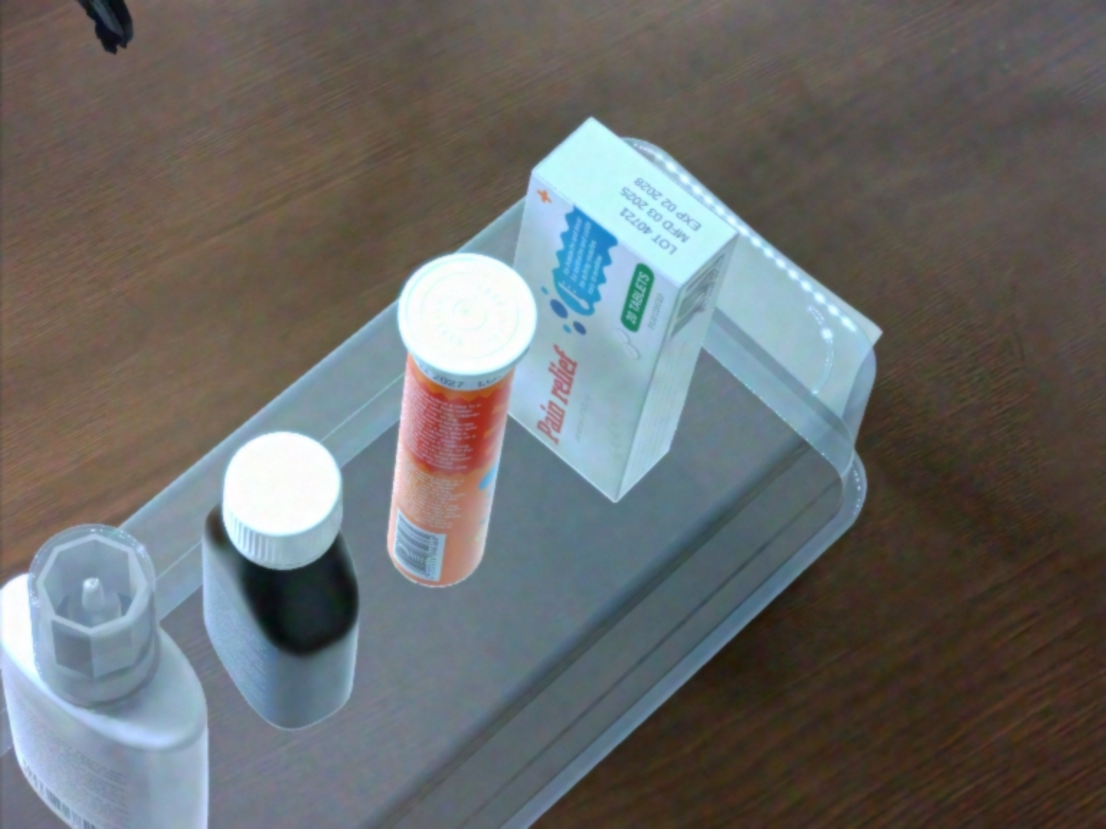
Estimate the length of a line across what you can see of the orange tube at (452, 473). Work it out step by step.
Real size: about 2.7 cm
Endpoints: (396, 465), (495, 480)
Size in pixels = sqrt((495 - 396)^2 + (480 - 465)^2) = 100 px
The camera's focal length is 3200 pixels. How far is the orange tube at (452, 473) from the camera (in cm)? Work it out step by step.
Depth = focal length * real size / size in pixels = 3200 * 2.7 / 100 = 86.4 cm
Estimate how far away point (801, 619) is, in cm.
102.4
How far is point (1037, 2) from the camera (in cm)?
114.1
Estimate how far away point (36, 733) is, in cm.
81.5
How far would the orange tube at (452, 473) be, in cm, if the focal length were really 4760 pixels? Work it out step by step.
Depth = focal length * real size / size in pixels = 4760 * 2.7 / 100 = 128.5 cm
